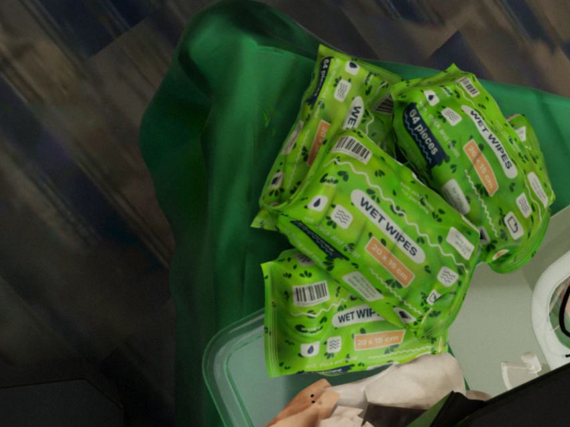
| the large wipes pack at pixel (432,131) range from camera | 53.8cm |
| point-to-point distance pixel (183,343)–the large wipes pack at pixel (432,131) | 47.8cm |
| Distance (pixel (118,29), pixel (324,11)) | 50.2cm |
| pixel (183,343) vs pixel (324,11) nearer | pixel (183,343) |
| pixel (326,146) depth (from camera) | 50.5cm |
